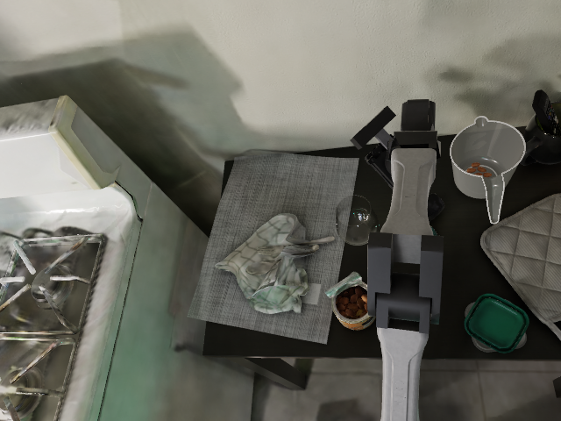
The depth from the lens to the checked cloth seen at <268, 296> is 99.3 cm.
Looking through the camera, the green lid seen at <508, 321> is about 81.7 cm away.
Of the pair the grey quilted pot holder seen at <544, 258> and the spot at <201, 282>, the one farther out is the spot at <201, 282>.
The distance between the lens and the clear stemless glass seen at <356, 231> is 91.6 cm.
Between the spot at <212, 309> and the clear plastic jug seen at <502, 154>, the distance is 70.8 cm.
